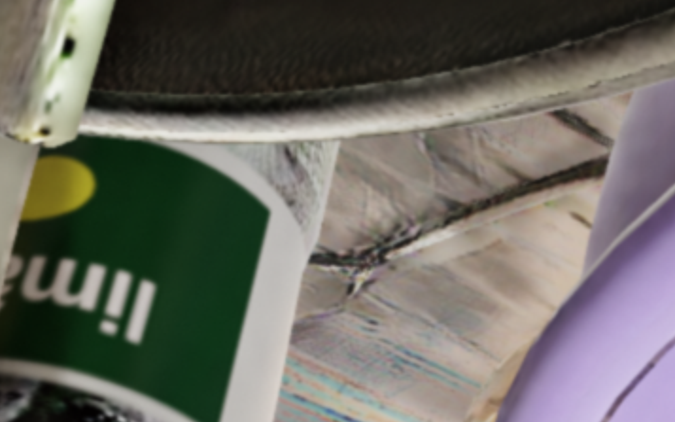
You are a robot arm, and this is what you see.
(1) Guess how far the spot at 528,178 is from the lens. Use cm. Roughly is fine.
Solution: 36cm
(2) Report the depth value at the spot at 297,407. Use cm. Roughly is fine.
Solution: 47cm
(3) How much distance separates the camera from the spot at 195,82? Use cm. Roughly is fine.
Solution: 12cm
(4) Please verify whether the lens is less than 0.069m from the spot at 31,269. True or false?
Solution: False
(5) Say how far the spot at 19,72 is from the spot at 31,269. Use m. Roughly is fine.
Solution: 0.05m
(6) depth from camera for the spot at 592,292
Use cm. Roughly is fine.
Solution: 13cm
